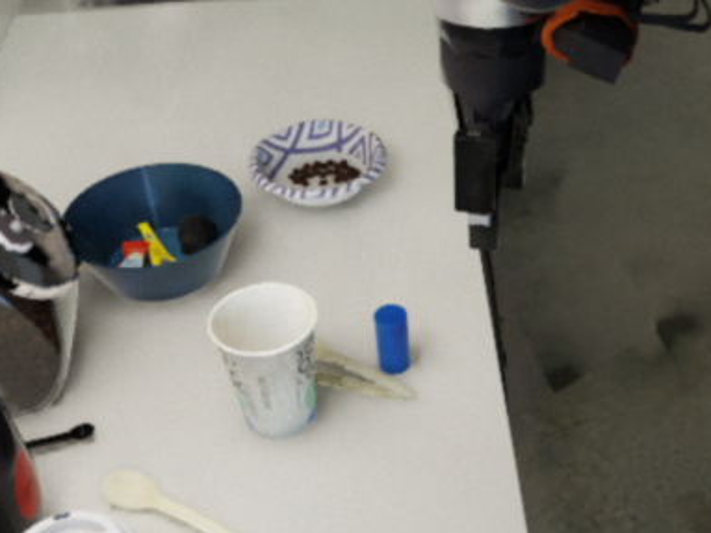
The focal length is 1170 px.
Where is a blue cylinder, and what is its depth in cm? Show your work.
Pixel: (394, 353)
Endpoints: (389, 304), (394, 375)
Apparent span = sqrt((394 - 389)^2 + (375 - 304)^2) = 71 px
Real span: about 6.6 cm
Distance from the camera = focal length * real span / apparent span = 1170 * 6.6 / 71 = 108.8 cm
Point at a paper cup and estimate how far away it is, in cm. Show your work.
Pixel: (260, 372)
Endpoints: (262, 284), (262, 437)
Apparent span = 437 - 284 = 153 px
Real span: about 13.1 cm
Distance from the camera = focal length * real span / apparent span = 1170 * 13.1 / 153 = 100.2 cm
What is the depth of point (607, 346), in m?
2.382
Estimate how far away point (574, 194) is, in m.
2.797
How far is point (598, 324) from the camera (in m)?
2.435
